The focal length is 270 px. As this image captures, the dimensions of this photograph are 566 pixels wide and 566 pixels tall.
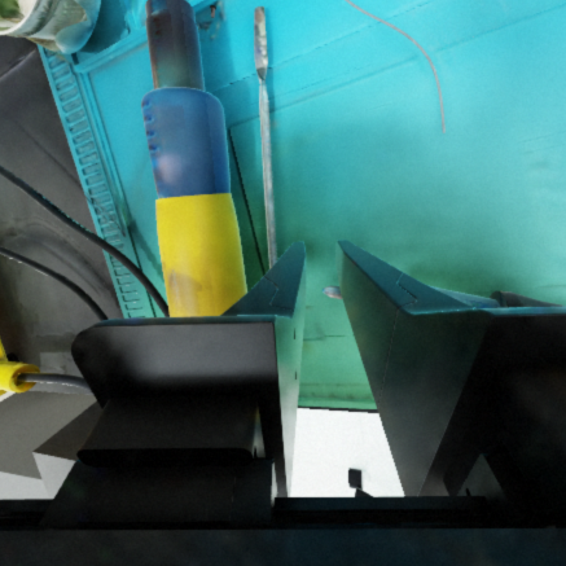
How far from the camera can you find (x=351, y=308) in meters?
0.092

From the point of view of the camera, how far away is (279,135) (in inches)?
4.68

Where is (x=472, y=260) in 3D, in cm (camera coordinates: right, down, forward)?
(8.1, -1.3, 11.6)

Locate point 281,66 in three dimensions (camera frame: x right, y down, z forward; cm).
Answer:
(-0.1, -10.3, 10.7)

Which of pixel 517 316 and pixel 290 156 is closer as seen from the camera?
pixel 517 316

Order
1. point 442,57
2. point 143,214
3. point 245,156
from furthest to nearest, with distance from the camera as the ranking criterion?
point 143,214 > point 245,156 > point 442,57

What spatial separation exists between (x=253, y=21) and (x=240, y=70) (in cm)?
2.1

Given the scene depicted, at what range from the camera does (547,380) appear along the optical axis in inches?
1.52

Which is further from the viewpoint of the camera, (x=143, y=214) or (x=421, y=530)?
(x=143, y=214)

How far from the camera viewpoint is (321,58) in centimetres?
10.2

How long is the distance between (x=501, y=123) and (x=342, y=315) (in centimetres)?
10.6

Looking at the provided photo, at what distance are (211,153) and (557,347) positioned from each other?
0.115 m

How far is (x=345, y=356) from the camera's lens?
0.152m

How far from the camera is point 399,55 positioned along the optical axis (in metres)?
0.094

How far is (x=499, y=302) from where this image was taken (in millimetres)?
106

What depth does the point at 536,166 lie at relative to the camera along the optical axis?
0.096 meters

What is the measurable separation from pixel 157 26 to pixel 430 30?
10.8 centimetres
